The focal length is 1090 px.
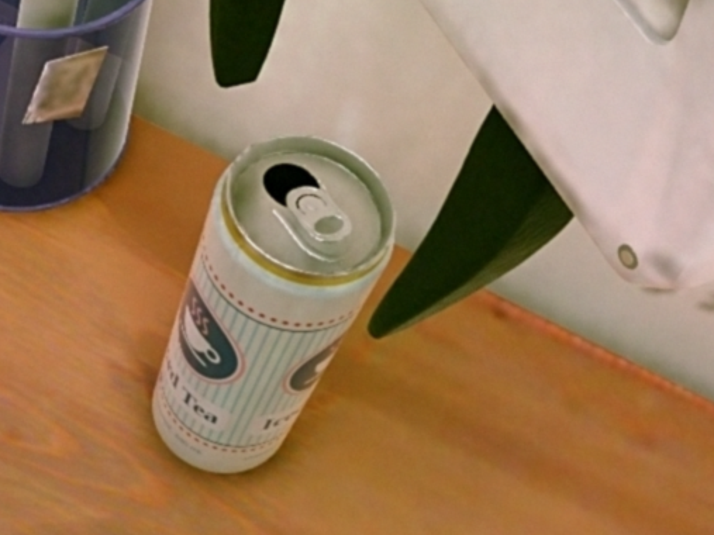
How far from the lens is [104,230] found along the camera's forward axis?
0.471 metres

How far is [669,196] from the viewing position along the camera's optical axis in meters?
0.178

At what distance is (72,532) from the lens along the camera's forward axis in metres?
0.394

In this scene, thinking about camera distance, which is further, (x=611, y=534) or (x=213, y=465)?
(x=611, y=534)

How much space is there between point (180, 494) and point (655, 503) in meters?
0.209

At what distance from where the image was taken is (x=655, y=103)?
17.7 cm

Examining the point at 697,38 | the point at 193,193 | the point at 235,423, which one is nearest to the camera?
the point at 697,38

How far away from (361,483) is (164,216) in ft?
0.484

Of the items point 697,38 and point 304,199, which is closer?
point 697,38

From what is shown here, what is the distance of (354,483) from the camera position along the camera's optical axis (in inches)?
17.29

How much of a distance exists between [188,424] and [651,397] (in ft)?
0.751

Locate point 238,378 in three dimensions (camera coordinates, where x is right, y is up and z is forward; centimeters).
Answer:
(-3.9, -3.6, 35.8)

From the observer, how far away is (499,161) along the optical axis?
0.724ft

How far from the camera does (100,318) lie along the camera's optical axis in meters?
0.446

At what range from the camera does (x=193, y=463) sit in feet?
1.365

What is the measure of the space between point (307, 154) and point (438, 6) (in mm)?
132

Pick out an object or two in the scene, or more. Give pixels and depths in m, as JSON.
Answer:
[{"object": "can", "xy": [235, 317], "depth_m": 0.333}]

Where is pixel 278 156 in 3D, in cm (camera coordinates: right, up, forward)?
(-2.4, 3.4, 33.7)
